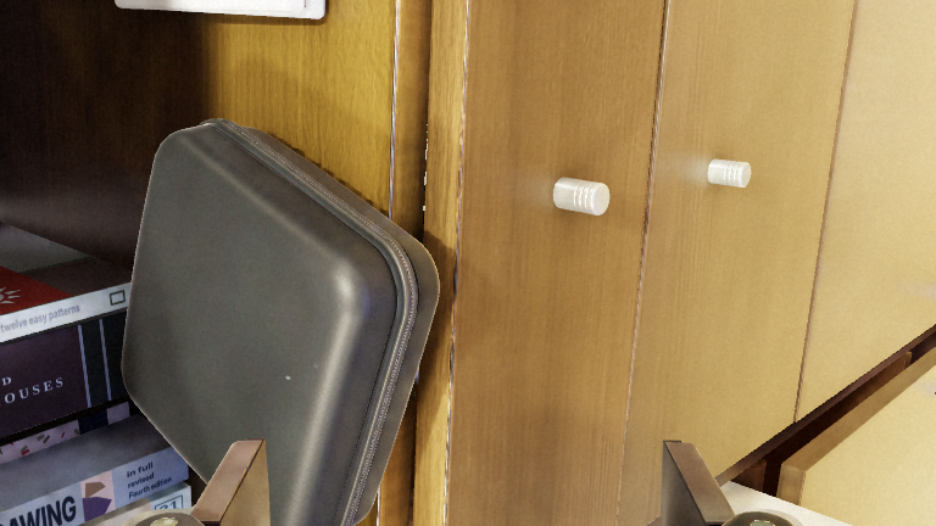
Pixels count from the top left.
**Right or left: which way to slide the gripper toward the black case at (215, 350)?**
Should be left.

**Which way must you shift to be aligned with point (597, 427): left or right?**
I'd say right.

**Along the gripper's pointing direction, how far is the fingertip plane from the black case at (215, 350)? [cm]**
Approx. 8.8 cm.

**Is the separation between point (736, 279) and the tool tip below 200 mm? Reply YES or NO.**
NO

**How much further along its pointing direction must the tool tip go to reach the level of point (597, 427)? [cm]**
About 17.3 cm along the axis.

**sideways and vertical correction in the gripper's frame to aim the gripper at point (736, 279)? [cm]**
To center point (736, 279) on the tool axis, the gripper moves 14.2 cm to the right and 1.7 cm down.

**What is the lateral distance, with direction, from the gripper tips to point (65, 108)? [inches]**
7.5 in to the left to line up with point (65, 108).

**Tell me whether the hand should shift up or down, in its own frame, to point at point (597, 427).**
To aim directly at point (597, 427), the end effector must shift, in its own frame, down.

